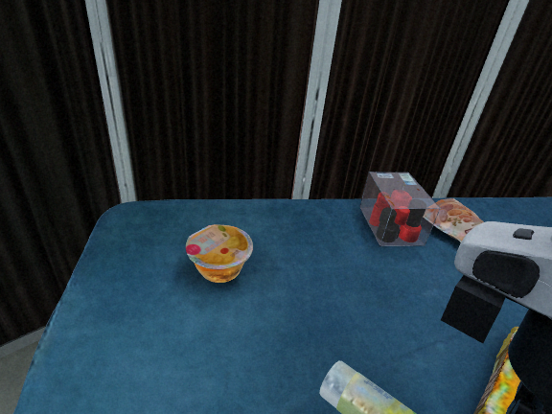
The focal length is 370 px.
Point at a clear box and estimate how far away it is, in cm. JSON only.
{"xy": [395, 196], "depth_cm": 60.7}
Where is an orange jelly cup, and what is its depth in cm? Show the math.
Pixel: (231, 243)
Edge pixels: (196, 268), (245, 232)
Size in the image = sqrt((245 - 196)^2 + (268 - 232)^2) = 61 px
Real size ≈ 8.5 cm
Distance from the camera = focal length * real size / size in the image = 370 * 8.5 / 61 = 51.6 cm
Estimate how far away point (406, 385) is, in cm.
42.7
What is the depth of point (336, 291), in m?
0.531
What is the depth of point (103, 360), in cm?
41.2
